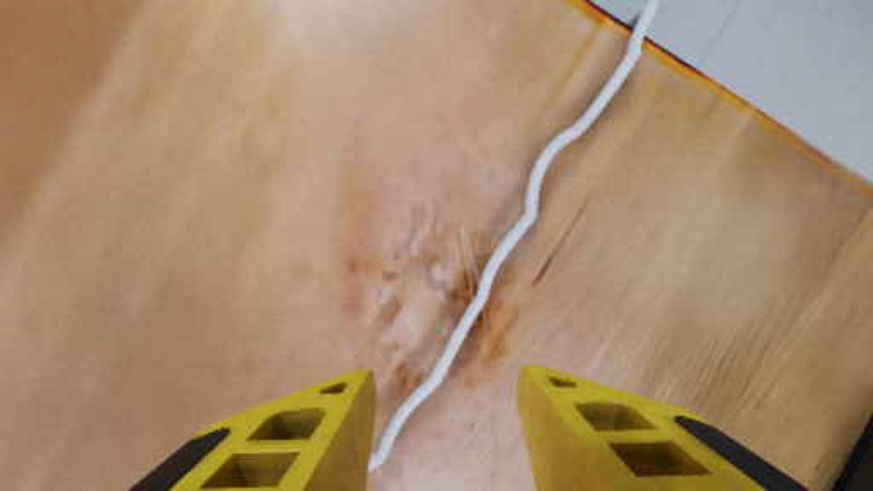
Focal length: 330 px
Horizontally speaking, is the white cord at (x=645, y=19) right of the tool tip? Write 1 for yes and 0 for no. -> 1
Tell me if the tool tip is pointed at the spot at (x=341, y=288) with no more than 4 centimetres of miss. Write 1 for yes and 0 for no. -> 0
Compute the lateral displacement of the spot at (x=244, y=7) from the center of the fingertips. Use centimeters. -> 10.9 centimetres left, roughly.
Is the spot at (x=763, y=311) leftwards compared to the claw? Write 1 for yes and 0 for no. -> 0
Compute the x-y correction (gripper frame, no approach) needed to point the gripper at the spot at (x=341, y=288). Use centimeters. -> Go 5.7 centimetres left and 3.1 centimetres down.
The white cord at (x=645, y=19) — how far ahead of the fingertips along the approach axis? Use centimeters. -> 14.9 centimetres or so.
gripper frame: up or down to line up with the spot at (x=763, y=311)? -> It's down in the gripper's frame.
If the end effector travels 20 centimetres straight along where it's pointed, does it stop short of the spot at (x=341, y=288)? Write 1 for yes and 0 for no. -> 0
